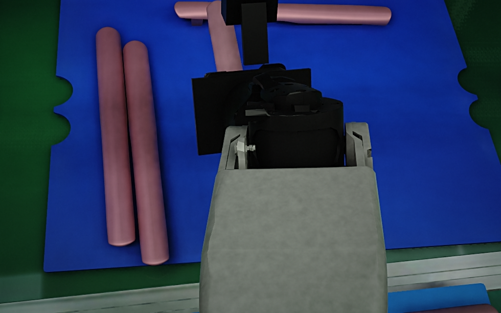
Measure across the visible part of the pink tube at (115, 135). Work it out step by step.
Real size ≈ 2.7 cm
Endpoints: (101, 137), (127, 135)
Size in pixels = √((127 - 101)² + (137 - 135)²) = 26 px
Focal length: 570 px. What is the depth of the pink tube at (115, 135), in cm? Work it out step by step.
Depth = focal length × real size / size in pixels = 570 × 2.7 / 26 = 59.2 cm
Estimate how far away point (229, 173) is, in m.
0.324
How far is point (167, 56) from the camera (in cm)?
67.4
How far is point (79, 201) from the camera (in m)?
0.578
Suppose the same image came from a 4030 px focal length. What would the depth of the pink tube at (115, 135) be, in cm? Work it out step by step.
Depth = focal length × real size / size in pixels = 4030 × 2.7 / 26 = 418.5 cm
